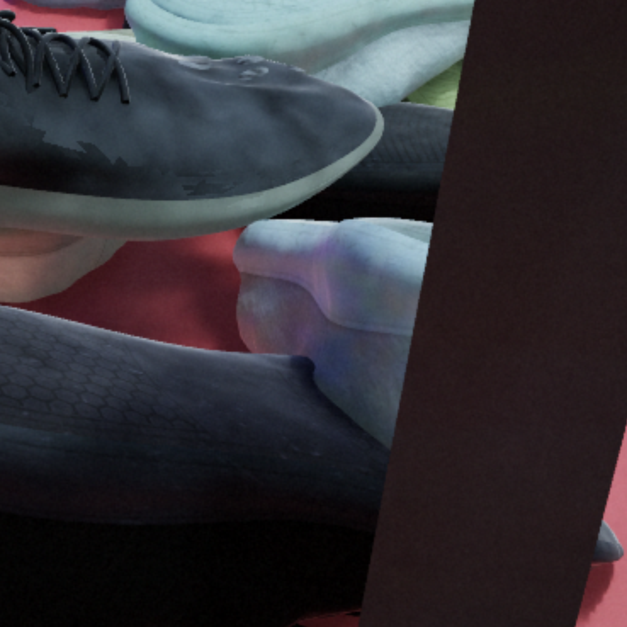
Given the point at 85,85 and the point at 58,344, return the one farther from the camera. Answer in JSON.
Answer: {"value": "point at 85,85"}
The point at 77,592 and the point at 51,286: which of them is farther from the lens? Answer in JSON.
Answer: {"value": "point at 51,286"}
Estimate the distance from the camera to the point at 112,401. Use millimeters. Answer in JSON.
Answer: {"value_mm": 419}
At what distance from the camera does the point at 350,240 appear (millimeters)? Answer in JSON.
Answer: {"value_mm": 479}
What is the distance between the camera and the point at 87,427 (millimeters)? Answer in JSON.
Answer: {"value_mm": 403}
